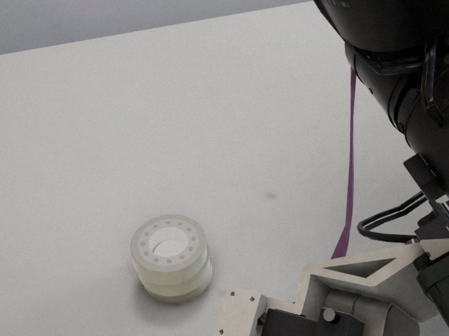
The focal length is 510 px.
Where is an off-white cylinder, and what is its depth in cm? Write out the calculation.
Location: (155, 263)
Edge pixels: (130, 249), (206, 249)
Span in the image = 206 - 130 = 76 px
Actual span ≈ 4.8 cm
Depth = focal length · actual span / span in the image = 510 · 4.8 / 76 = 32.2 cm
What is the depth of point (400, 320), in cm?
18.3
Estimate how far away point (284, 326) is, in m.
0.177
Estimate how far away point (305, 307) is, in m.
0.180
